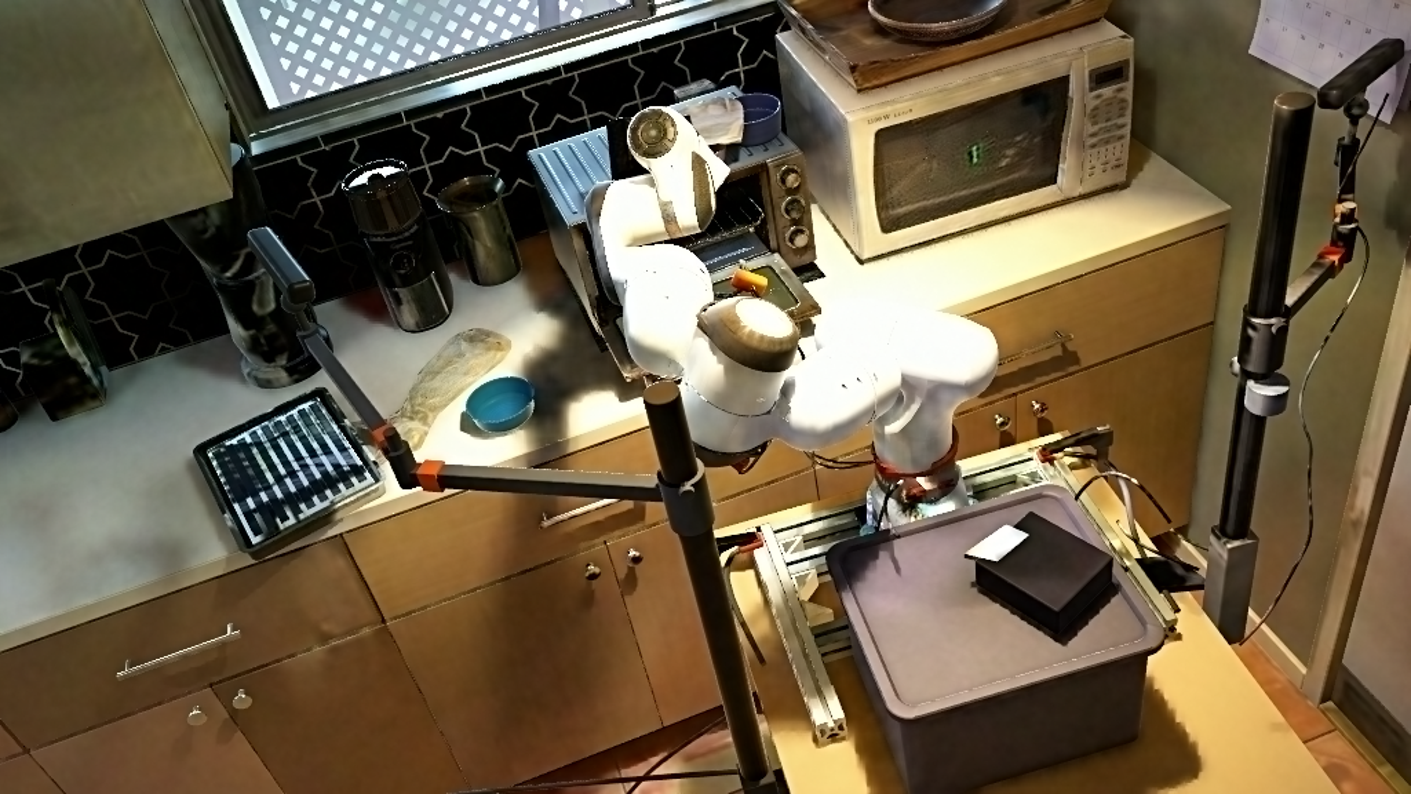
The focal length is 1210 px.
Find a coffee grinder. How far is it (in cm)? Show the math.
Location: (416, 254)
Edges: (370, 162), (431, 329)
Span in the image = √((431 - 370)² + (329 - 162)²) = 178 px
True span ≈ 32.5 cm
Depth = focal length · true span / span in the image = 1210 · 32.5 / 178 = 220.9 cm
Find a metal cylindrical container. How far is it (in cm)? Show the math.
Location: (482, 221)
Edges: (467, 177), (491, 286)
Span in the image = √((491 - 467)² + (286 - 177)²) = 112 px
True span ≈ 21.2 cm
Depth = focal length · true span / span in the image = 1210 · 21.2 / 112 = 229.0 cm
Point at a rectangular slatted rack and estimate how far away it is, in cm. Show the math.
Location: (295, 455)
Edges: (230, 499), (346, 440)
Span in the image = √((346 - 230)² + (499 - 440)²) = 130 px
True span ≈ 20.3 cm
Depth = focal length · true span / span in the image = 1210 · 20.3 / 130 = 188.9 cm
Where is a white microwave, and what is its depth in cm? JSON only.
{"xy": [1020, 119], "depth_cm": 208.5}
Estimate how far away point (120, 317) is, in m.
2.288
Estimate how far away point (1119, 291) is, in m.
2.185
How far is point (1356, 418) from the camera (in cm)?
202.1
